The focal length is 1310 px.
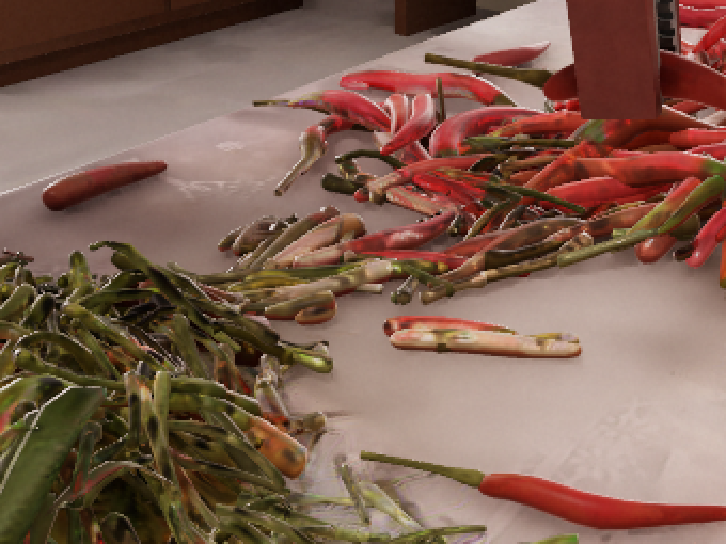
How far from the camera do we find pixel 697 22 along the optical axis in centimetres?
70.7

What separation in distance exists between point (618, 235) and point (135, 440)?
20.6 cm

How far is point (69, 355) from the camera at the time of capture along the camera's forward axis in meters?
0.315

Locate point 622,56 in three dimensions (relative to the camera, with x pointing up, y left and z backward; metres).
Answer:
(0.049, -0.059, -0.298)

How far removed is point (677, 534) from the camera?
30.2cm

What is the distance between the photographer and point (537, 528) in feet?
1.003

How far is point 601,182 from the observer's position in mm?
464

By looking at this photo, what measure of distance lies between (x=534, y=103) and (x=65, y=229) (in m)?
0.228

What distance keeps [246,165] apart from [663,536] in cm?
27.3

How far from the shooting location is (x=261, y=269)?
0.421 m

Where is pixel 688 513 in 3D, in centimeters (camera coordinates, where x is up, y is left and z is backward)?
(-5.7, -7.7, -30.2)

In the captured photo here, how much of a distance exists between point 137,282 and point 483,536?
12.0 centimetres

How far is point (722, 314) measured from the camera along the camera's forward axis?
40.4 centimetres

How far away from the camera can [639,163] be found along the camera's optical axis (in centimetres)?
46.1
